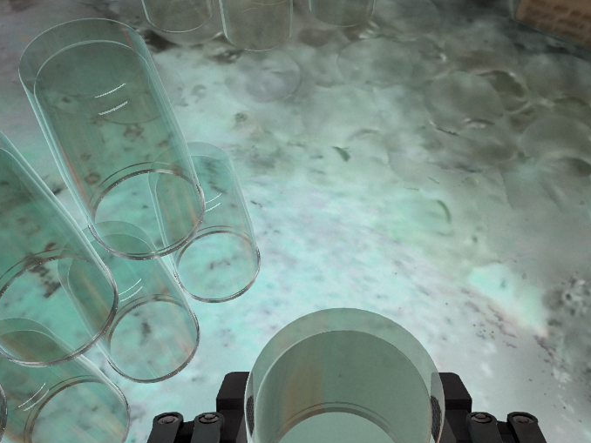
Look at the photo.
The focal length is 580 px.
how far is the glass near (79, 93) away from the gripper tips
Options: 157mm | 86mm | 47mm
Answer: 157mm
